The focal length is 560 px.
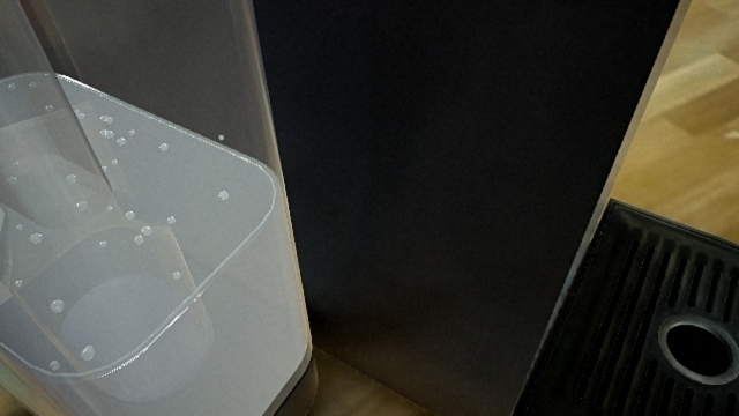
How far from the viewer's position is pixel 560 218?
4.65 inches

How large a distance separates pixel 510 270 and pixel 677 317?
113 mm

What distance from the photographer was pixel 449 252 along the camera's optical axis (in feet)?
0.48

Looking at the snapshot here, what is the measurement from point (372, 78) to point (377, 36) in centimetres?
1.0

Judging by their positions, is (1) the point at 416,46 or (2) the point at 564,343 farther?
(2) the point at 564,343

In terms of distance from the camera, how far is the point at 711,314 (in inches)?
8.38

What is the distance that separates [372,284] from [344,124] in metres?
0.06

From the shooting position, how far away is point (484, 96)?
0.11 meters

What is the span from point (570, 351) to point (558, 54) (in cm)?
13.9

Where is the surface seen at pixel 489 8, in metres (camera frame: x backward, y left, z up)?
(-0.096, -0.021, 0.034)

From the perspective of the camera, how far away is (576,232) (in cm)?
11.8

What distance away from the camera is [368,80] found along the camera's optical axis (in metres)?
0.12

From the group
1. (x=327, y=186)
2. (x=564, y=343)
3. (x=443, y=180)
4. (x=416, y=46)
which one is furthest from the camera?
(x=564, y=343)

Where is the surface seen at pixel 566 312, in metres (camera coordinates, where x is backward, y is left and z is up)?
(-0.215, -0.075, -0.040)

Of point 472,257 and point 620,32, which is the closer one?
point 620,32

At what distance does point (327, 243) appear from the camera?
176 mm

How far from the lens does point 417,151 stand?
0.13 metres

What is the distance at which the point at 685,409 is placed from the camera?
0.22 meters

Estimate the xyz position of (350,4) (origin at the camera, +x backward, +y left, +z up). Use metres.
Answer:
(-0.111, 0.004, 0.040)

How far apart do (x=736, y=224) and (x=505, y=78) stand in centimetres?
24.4

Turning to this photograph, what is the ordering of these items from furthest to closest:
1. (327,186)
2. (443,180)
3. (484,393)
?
(484,393) > (327,186) > (443,180)

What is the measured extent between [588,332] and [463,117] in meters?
0.13

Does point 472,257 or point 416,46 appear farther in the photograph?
point 472,257
